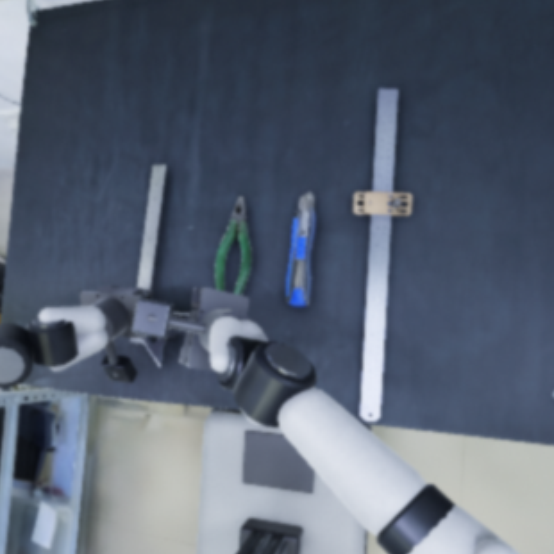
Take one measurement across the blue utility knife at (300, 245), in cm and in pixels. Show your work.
Physical span ≈ 17.3 cm
Edges: (296, 307), (305, 193)
Span in pixels = sqrt((305 - 296)^2 + (307 - 193)^2) = 114 px
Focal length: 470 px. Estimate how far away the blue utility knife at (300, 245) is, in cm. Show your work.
Depth = focal length * physical span / span in pixels = 470 * 17.3 / 114 = 71.3 cm
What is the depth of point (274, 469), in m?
1.293
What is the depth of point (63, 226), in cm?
84.1
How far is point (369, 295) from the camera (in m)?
0.657
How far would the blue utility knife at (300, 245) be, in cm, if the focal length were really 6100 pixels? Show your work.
Depth = focal length * physical span / span in pixels = 6100 * 17.3 / 114 = 925.7 cm
